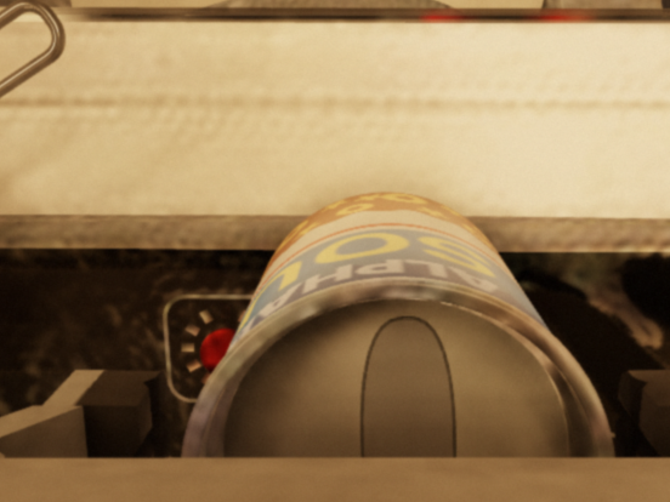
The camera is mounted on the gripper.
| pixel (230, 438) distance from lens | 13 centimeters |
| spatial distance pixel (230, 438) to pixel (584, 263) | 10 centimeters |
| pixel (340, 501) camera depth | 8 centimeters |
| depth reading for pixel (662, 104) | 18 centimeters |
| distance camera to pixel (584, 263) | 19 centimeters |
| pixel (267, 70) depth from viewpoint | 19 centimeters |
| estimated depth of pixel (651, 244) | 19 centimeters |
